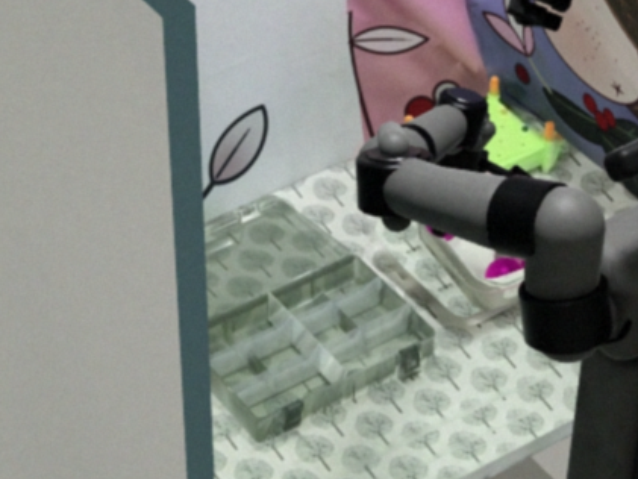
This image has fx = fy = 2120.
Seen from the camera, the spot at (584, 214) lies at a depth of 2.2 metres.
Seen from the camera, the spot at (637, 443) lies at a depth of 2.4 metres.
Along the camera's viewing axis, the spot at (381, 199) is 2.4 metres out.
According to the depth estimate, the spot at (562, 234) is 2.2 metres from the camera.
